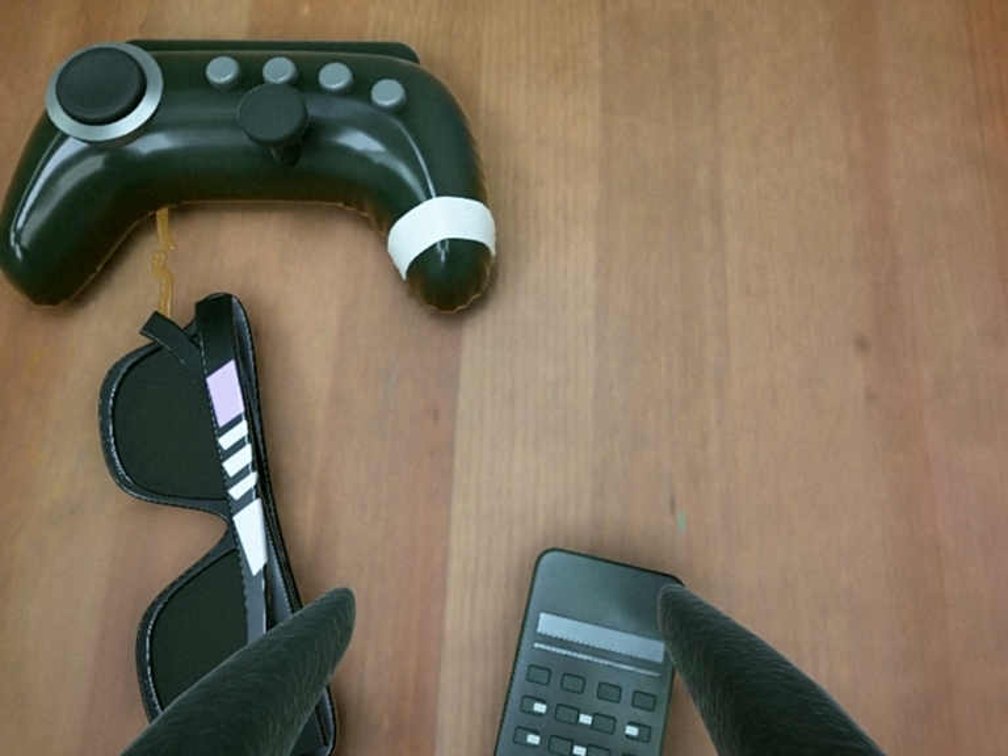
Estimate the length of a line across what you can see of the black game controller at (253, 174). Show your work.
Actual span ~ 14.7 cm
Edges: (14, 171), (485, 177)
Span in the image = sqrt((485 - 14)**2 + (177 - 171)**2) = 471 px
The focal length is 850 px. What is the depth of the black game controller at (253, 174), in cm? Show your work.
Depth = focal length * actual span / span in the image = 850 * 14.7 / 471 = 26.5 cm
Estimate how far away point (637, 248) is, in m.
0.290
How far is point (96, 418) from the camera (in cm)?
27.3
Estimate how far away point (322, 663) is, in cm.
16.2
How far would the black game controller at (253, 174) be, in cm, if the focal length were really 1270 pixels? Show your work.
Depth = focal length * actual span / span in the image = 1270 * 14.7 / 471 = 39.6 cm
